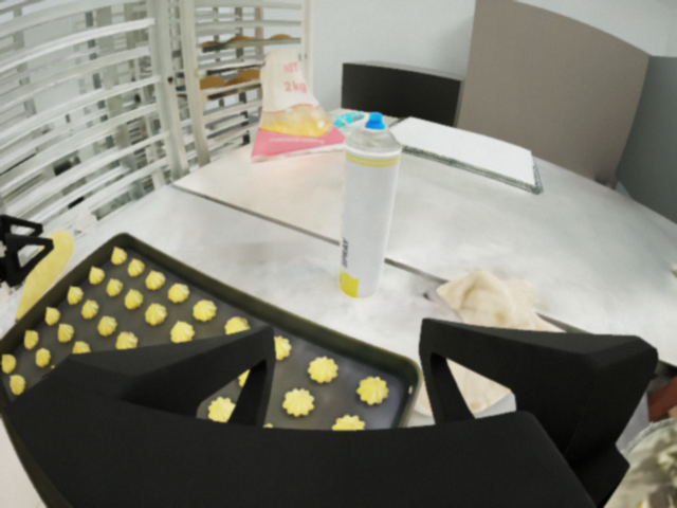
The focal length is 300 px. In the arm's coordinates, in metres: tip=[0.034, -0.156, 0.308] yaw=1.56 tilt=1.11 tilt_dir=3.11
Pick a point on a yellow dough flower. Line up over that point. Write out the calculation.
Yellow dough flower: at (317, 369)
Spot straight below the gripper: (334, 460)
Gap right in the picture: about -0.019 m
Gap up in the picture: about 0.103 m
Picture right, in the arm's axes = (cos(yaw), sin(yaw)) = (cos(1.56), sin(1.56)) = (0.011, 1.000)
Picture up, in the arm's axes = (-sin(yaw), cos(yaw)) = (-1.000, 0.011)
Move = gap right * picture right + gap up * picture up = -0.019 * (0.011, 1.000) + 0.103 * (-1.000, 0.011) = (-0.103, -0.018) m
Target = tip + move = (0.034, -0.156) + (-0.103, -0.018) = (-0.069, -0.174) m
Length of the move = sqrt((-0.103)^2 + (-0.018)^2) = 0.105 m
Already lined up (within 0.02 m)? 0.105 >= 0.02, so no
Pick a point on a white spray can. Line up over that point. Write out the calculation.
White spray can: at (370, 225)
Spot straight below the gripper: (334, 460)
Gap right in the picture: about 0.040 m
Gap up in the picture: about 0.233 m
Picture right, in the arm's axes = (cos(yaw), sin(yaw)) = (cos(1.56), sin(1.56)) = (0.011, 1.000)
Picture up, in the arm's axes = (-sin(yaw), cos(yaw)) = (-1.000, 0.011)
Move = gap right * picture right + gap up * picture up = 0.040 * (0.011, 1.000) + 0.233 * (-1.000, 0.011) = (-0.233, 0.043) m
Target = tip + move = (0.034, -0.156) + (-0.233, 0.043) = (-0.199, -0.113) m
Length of the move = sqrt((-0.233)^2 + 0.043^2) = 0.237 m
Already lined up (within 0.02 m)? 0.237 >= 0.02, so no
